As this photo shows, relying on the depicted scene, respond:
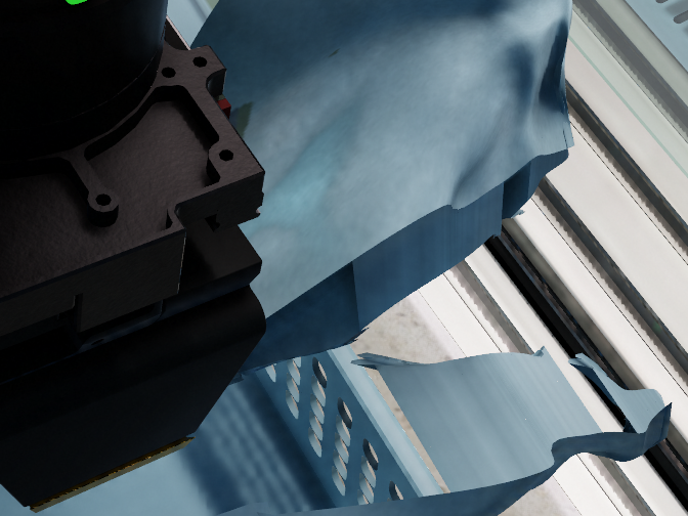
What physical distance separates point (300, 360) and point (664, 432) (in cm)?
18.4

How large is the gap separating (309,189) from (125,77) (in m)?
0.078

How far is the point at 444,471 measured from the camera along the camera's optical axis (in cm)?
38.1

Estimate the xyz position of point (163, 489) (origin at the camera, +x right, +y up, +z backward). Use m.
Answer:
(-0.056, -0.072, -0.584)

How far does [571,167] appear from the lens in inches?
25.71

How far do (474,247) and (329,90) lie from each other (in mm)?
45

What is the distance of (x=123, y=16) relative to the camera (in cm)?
29.0

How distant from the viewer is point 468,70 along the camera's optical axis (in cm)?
36.0

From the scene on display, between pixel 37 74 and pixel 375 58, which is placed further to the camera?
pixel 375 58

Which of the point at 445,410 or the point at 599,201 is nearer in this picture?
the point at 445,410

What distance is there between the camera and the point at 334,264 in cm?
36.6

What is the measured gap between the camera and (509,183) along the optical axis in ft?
1.254

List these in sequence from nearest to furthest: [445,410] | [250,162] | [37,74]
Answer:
1. [37,74]
2. [250,162]
3. [445,410]

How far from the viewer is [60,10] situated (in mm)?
279

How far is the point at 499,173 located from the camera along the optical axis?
36.7cm

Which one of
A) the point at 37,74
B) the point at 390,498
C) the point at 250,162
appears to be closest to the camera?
the point at 37,74

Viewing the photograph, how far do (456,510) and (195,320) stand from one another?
0.257ft

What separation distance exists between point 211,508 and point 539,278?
0.150 meters

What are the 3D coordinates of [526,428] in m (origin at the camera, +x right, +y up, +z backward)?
(0.037, -0.035, -0.384)

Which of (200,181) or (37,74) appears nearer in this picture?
(37,74)

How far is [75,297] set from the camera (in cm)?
29.9

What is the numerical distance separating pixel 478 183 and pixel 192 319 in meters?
0.068

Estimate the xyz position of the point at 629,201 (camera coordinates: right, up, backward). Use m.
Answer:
(0.098, 0.020, -0.645)
